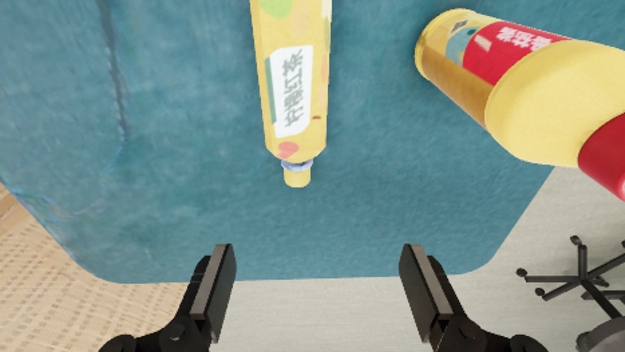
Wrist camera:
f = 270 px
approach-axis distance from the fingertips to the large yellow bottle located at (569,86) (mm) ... 19
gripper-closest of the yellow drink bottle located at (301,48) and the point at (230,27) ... yellow drink bottle located at (301,48)
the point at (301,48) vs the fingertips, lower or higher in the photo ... higher
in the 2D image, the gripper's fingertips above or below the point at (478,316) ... above
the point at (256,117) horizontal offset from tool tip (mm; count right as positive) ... -60
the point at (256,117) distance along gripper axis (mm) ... 177
